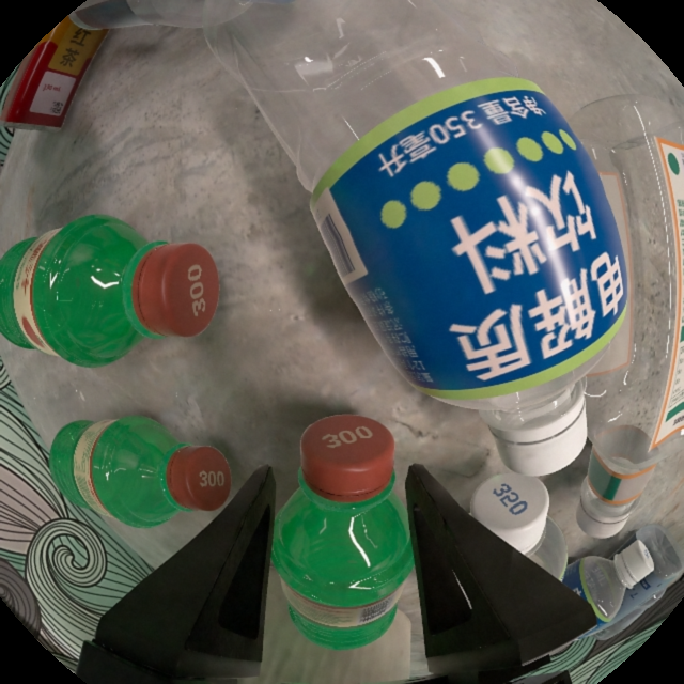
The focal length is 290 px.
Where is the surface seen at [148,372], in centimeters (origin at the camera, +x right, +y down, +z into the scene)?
(-10.8, 1.7, 13.8)

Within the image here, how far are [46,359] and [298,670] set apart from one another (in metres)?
0.315

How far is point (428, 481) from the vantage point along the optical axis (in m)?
0.082

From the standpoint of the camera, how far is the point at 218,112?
0.089 m

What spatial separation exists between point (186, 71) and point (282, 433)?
184mm

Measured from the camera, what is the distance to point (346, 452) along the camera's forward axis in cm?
7.9

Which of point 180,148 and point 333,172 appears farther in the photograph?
point 180,148

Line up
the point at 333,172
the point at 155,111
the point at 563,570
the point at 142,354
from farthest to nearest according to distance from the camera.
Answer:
the point at 142,354 > the point at 155,111 > the point at 563,570 > the point at 333,172

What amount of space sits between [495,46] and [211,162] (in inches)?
4.94

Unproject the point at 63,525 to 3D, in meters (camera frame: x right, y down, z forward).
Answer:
(-0.404, 0.266, 0.226)

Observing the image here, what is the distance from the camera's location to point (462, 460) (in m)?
0.117

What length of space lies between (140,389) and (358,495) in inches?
5.60

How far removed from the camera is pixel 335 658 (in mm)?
109

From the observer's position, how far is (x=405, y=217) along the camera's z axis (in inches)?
1.45

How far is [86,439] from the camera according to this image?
0.361 feet

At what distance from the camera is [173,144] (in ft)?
0.316

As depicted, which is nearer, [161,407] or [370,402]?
[370,402]

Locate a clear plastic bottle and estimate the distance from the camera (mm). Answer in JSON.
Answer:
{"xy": [387, 161], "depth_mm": 35}

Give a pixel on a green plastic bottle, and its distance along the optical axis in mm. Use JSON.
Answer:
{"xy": [355, 580], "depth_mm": 76}
